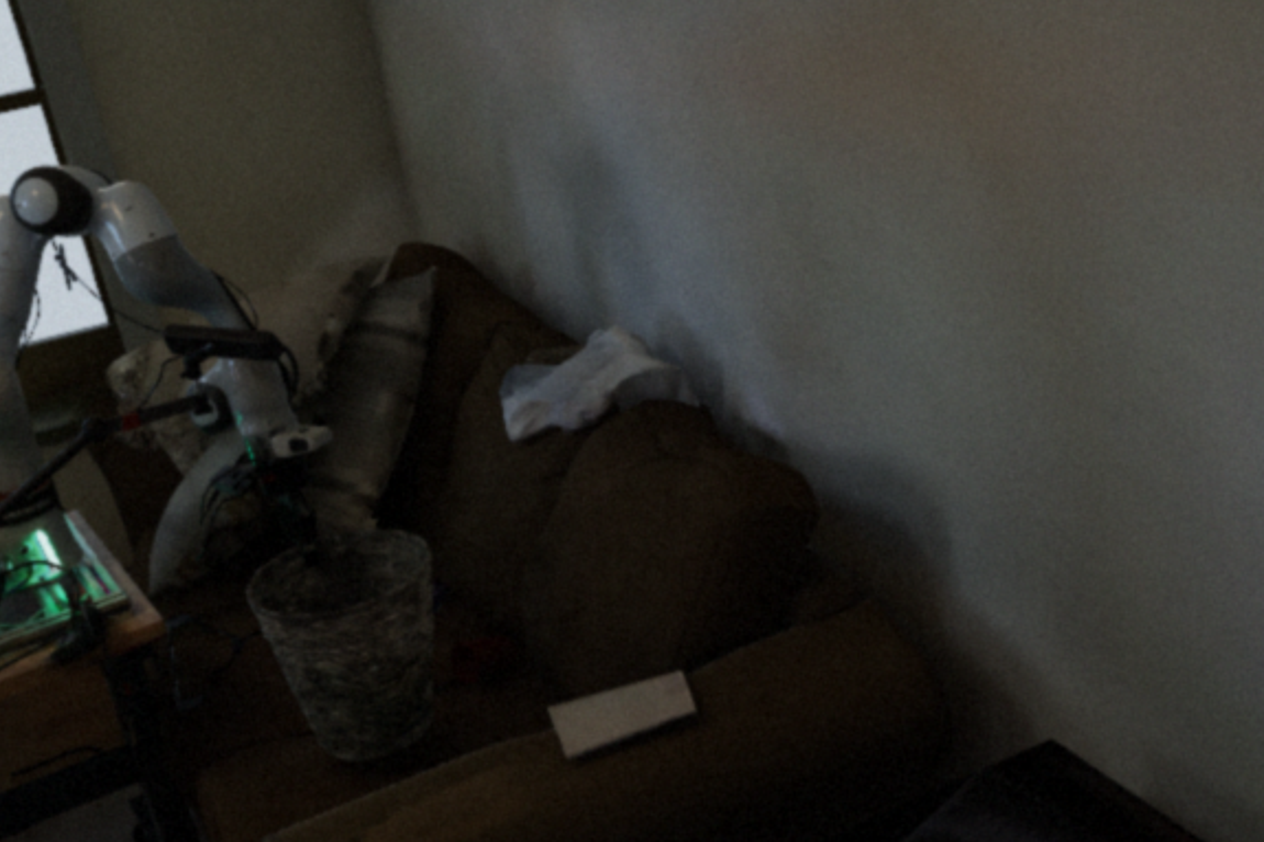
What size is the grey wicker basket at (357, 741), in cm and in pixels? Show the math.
Physical span ≈ 35.1 cm
Edges: (339, 534), (339, 757)
Span in pixels = 757 − 534 = 223 px
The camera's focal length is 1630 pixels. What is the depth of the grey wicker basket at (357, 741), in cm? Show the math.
Distance from the camera = focal length × physical span ÷ span in pixels = 1630 × 35.1 ÷ 223 = 256.6 cm
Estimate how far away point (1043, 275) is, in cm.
184.9
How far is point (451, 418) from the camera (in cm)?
326.1
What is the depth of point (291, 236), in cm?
407.0
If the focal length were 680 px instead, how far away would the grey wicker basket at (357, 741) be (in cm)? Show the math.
Distance from the camera = focal length × physical span ÷ span in pixels = 680 × 35.1 ÷ 223 = 107.0 cm
